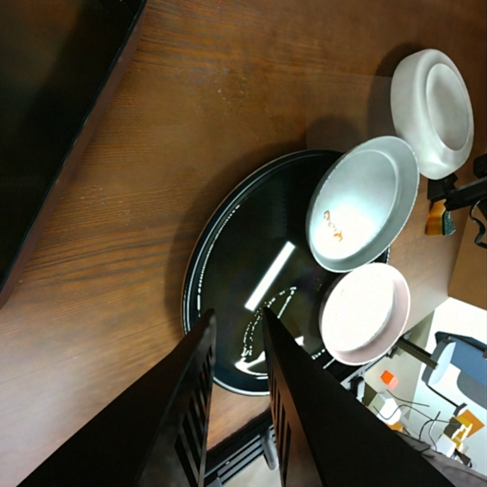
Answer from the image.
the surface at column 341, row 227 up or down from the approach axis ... down
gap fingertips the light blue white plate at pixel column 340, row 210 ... 9.1 inches
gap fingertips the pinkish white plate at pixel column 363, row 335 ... 14.4 inches
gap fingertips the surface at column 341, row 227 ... 9.4 inches
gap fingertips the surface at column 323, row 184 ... 7.1 inches
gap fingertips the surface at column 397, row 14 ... 16.7 inches
